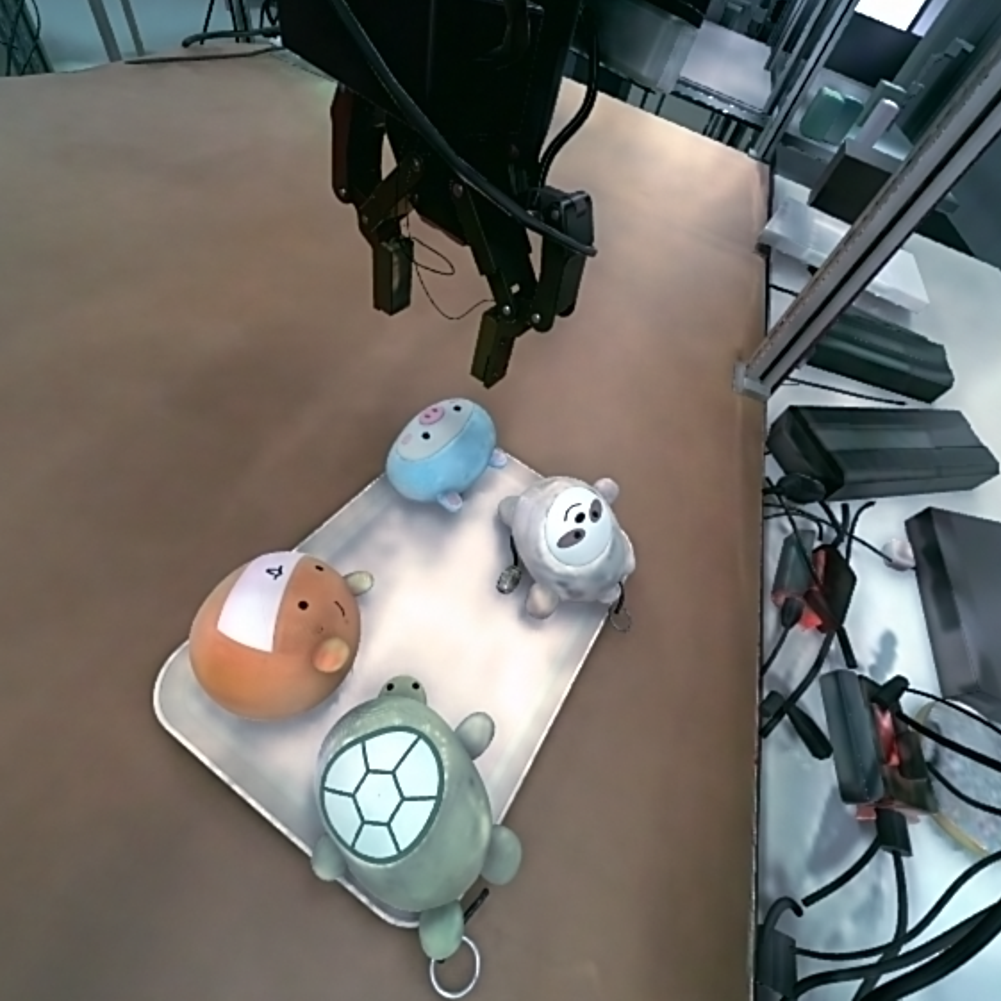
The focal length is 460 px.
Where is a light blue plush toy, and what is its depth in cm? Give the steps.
Position in the image: (455, 439)
Opposite edges: (402, 497), (488, 414)
Apparent size = √((488 − 402)² + (497 − 414)²) = 120 px
Actual size ≈ 10.3 cm
Distance from the camera = focal length × actual size / apparent size = 460 × 10.3 / 120 = 39.5 cm
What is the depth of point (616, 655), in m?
0.365
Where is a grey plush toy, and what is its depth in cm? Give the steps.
Position in the image: (555, 512)
Opposite edges: (565, 600), (567, 476)
Apparent size = √((567 − 565)² + (600 − 476)²) = 124 px
Actual size ≈ 9.5 cm
Distance from the camera = focal length × actual size / apparent size = 460 × 9.5 / 124 = 35.2 cm
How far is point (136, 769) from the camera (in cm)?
25.8
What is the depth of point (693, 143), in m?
1.322
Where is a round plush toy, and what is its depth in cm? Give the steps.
Position in the image: (239, 634)
Opposite edges: (198, 612), (354, 659)
Apparent size = √((354 − 198)² + (659 − 612)²) = 163 px
Actual size ≈ 8.7 cm
Distance from the camera = focal length × actual size / apparent size = 460 × 8.7 / 163 = 24.6 cm
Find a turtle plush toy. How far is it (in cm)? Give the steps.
Position in the image: (389, 748)
Opposite edges: (314, 793), (517, 870)
Apparent size = √((517 − 314)² + (870 − 793)²) = 217 px
Actual size ≈ 11.0 cm
Distance from the camera = focal length × actual size / apparent size = 460 × 11.0 / 217 = 23.3 cm
